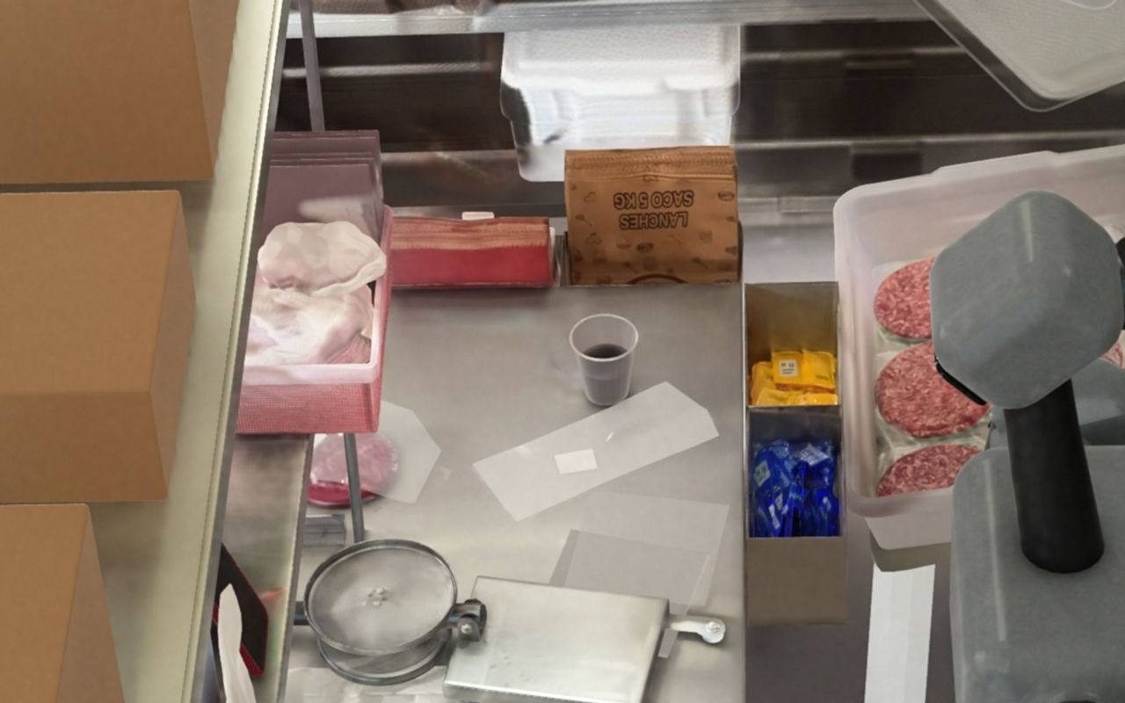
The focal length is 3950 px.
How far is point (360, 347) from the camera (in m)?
3.718
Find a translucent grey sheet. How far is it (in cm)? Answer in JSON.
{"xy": [606, 545], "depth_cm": 416.0}
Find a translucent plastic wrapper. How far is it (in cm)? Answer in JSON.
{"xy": [595, 449], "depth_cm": 427.3}
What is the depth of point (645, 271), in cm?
452.8
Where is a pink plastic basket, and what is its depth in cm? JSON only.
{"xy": [337, 414], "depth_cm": 368.5}
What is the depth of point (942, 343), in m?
3.333
